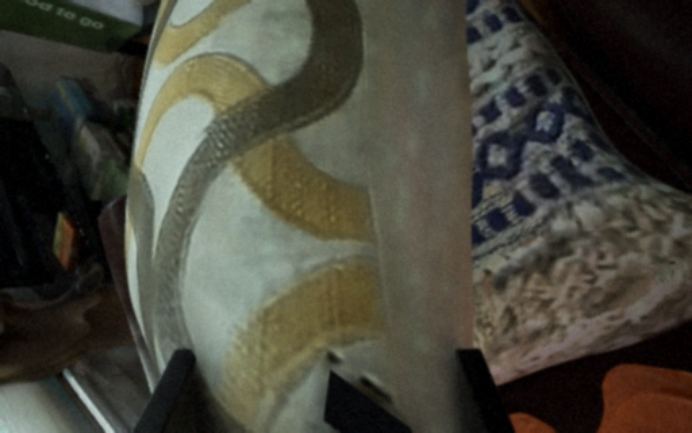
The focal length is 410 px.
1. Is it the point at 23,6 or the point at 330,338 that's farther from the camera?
the point at 23,6
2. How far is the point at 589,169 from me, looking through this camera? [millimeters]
288 mm
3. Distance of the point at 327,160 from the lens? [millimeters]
130 mm
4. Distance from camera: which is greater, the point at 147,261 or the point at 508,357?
the point at 508,357
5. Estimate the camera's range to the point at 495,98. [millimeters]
322 mm
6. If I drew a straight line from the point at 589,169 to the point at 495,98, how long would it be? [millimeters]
87 mm
